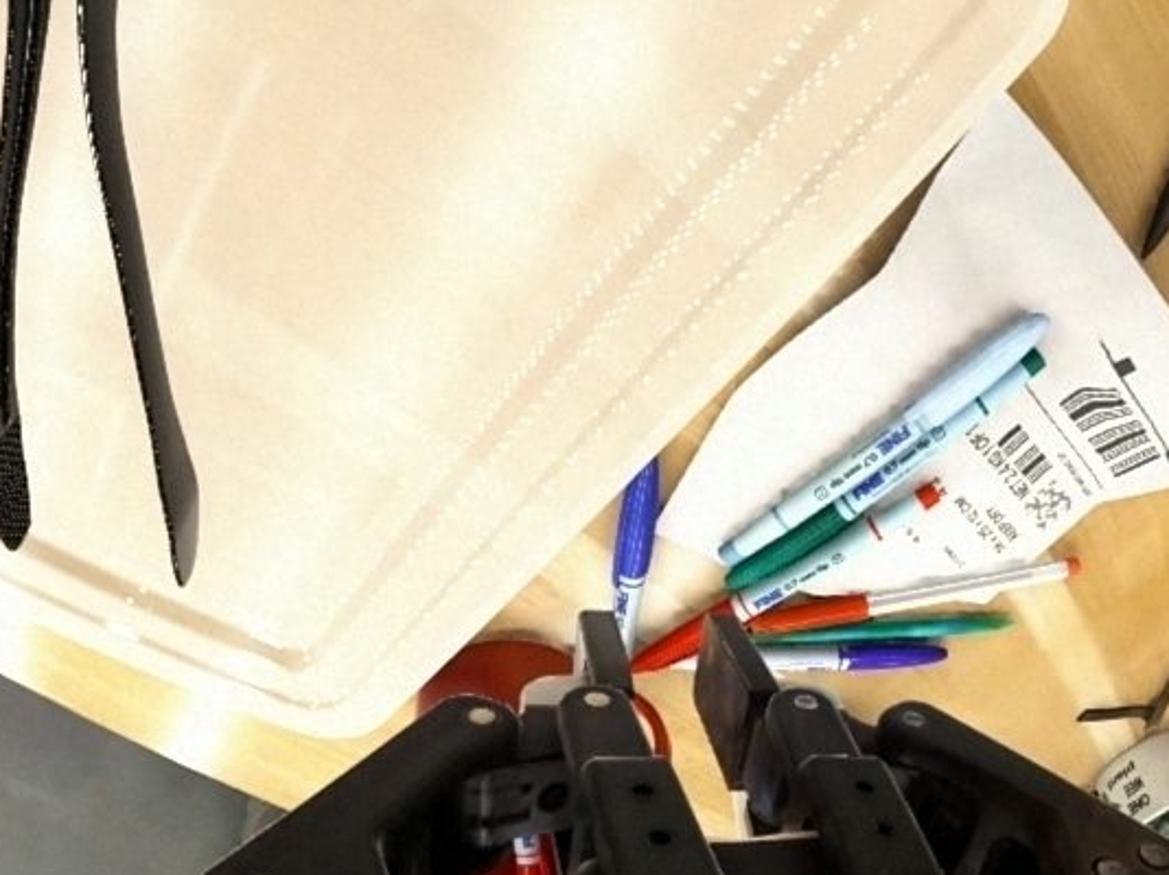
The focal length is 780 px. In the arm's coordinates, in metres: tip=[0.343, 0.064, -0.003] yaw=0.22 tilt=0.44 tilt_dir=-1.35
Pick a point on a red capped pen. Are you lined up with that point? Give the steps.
Red capped pen: pixel (1056, 567)
Going straight down, the gripper lands at: (621, 436)
Gap right in the image ≈ 0.198 m
Gap up in the image ≈ -0.054 m
Image right, in the arm's axes = (cos(yaw), sin(yaw)) = (cos(0.22), sin(0.22)) = (0.976, 0.218)
Image up, in the arm's axes = (-sin(yaw), cos(yaw)) = (-0.218, 0.976)
Move = gap right * image right + gap up * image up = 0.198 * (0.976, 0.218) + (-0.054) * (-0.218, 0.976) = (0.205, -0.010) m
New position = tip + move = (0.343, 0.064) + (0.205, -0.010) = (0.548, 0.054) m
Distance to move = sqrt(0.205^2 + (-0.010)^2) = 0.205 m
Lined up (within 0.02 m)? 0.205 >= 0.02, so no
